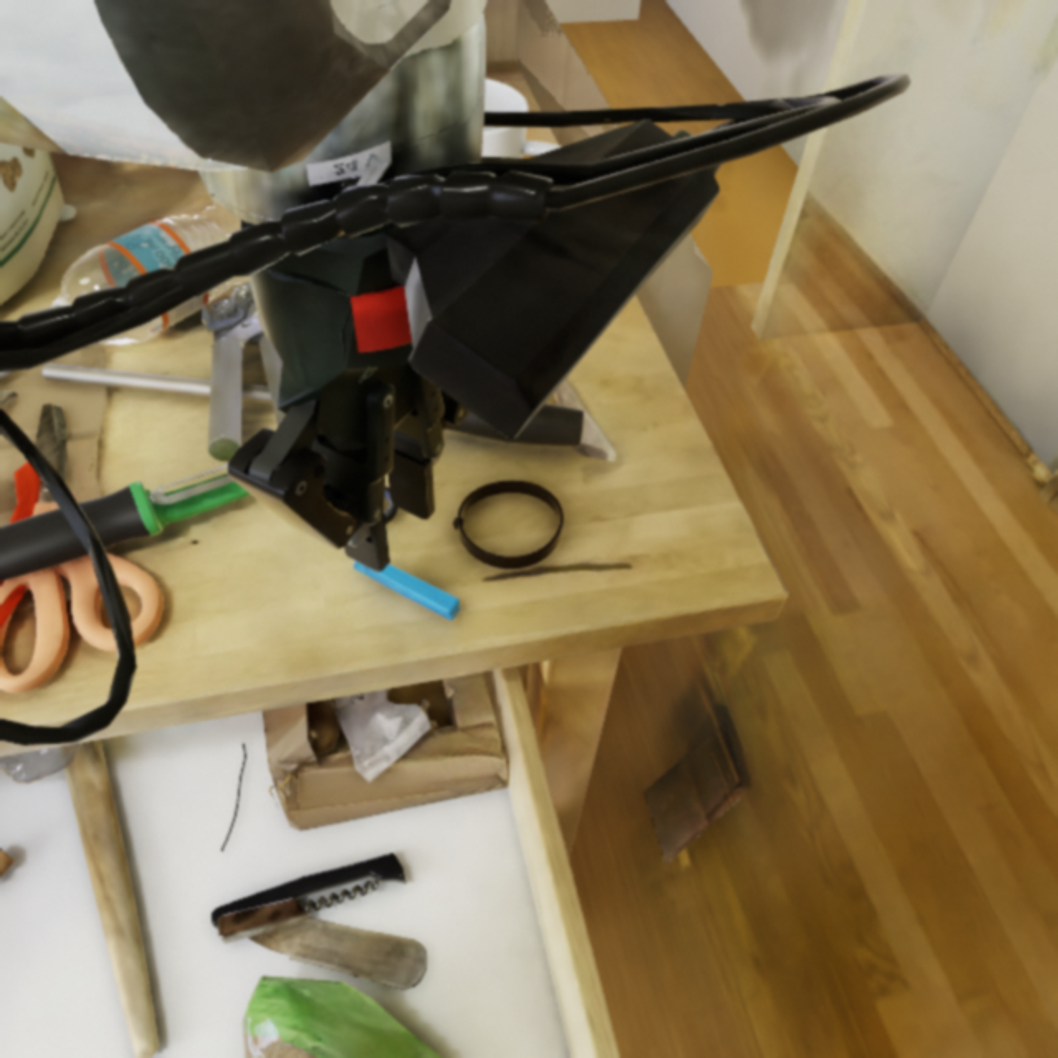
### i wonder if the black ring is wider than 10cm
no

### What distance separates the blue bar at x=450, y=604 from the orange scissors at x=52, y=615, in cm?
approximately 19.6cm

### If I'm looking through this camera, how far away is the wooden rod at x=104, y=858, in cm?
approximately 54.7cm

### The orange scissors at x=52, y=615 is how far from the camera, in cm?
approximately 43.7cm

